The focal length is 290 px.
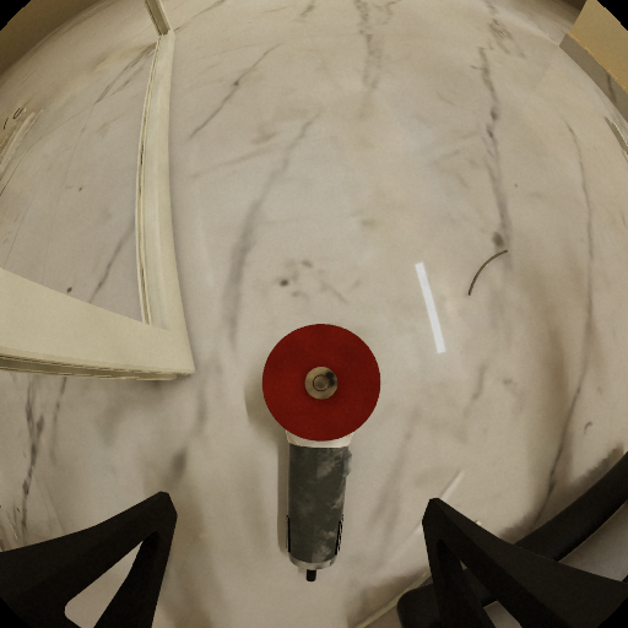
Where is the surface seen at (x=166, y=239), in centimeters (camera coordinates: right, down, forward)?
(-19.3, -9.7, 34.0)

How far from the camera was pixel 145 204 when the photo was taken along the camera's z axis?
35.0 centimetres

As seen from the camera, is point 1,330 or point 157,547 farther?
point 1,330

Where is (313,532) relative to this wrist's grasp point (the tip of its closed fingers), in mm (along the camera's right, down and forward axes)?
(5, 148, 151)

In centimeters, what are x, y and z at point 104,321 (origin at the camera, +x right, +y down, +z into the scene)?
(-15.8, 0.6, 18.1)

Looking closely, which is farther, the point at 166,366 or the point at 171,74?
the point at 171,74

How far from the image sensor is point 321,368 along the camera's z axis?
0.236 metres

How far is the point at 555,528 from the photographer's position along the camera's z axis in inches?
7.80

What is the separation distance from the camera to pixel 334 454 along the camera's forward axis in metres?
0.252

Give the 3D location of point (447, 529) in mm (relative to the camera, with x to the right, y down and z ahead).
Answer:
(39, 63, 63)

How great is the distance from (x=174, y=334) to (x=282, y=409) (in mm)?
157

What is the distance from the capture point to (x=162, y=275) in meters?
0.309

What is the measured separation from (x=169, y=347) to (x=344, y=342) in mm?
181

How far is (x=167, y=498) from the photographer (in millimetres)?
78

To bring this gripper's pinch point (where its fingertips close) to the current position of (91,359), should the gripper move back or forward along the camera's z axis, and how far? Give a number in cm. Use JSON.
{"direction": "forward", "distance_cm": 7.3}

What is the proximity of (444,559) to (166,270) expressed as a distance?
0.364 metres

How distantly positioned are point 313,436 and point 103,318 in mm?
192

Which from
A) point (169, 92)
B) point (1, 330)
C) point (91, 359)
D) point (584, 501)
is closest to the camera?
point (1, 330)

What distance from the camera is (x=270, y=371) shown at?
0.240 meters

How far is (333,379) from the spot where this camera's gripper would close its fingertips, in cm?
15.5

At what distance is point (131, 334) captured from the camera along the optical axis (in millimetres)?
215

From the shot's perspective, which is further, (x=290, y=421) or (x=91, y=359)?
(x=290, y=421)

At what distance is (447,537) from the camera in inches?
2.42

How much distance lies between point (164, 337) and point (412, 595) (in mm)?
401

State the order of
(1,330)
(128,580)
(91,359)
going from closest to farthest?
(128,580)
(1,330)
(91,359)

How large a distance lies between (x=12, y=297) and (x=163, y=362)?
6.77 inches

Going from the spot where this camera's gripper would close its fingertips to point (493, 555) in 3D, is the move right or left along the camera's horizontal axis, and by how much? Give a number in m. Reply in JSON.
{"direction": "right", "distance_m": 0.047}
